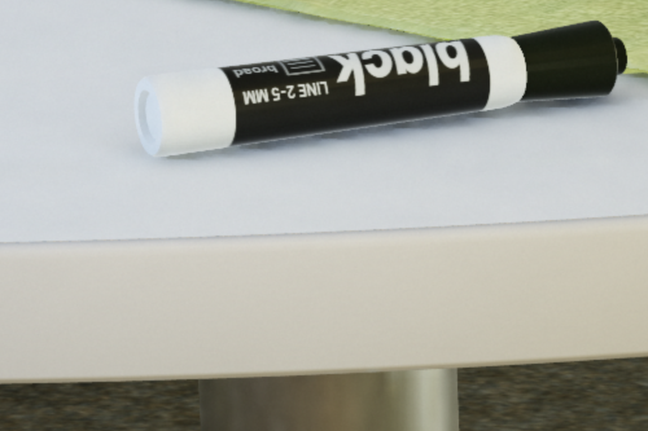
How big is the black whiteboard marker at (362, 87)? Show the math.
Real span ≈ 9.3 cm
Opposite edges: (135, 118), (526, 66)
Apparent span = √((526 - 135)² + (118 - 66)²) = 394 px
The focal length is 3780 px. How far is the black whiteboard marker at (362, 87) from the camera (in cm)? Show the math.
Distance = focal length × real span / apparent span = 3780 × 9.3 / 394 = 89.2 cm
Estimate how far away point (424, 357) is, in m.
0.777
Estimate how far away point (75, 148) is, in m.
0.864
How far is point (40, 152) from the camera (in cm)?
86.2
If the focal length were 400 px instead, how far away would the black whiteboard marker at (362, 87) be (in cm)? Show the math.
Distance = focal length × real span / apparent span = 400 × 9.3 / 394 = 9.4 cm
